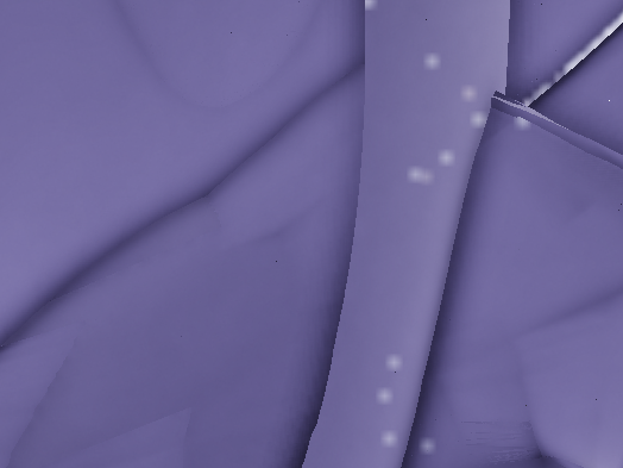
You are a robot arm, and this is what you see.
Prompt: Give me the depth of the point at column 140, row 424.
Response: 2.9 centimeters

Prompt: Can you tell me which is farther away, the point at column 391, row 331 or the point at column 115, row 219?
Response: the point at column 115, row 219

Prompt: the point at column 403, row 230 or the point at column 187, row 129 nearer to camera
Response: the point at column 403, row 230

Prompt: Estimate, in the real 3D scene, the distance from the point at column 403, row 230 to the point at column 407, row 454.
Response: 1.1 centimeters

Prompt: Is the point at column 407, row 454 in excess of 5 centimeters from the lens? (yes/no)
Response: no

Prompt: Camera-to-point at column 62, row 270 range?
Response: 4.2 centimeters

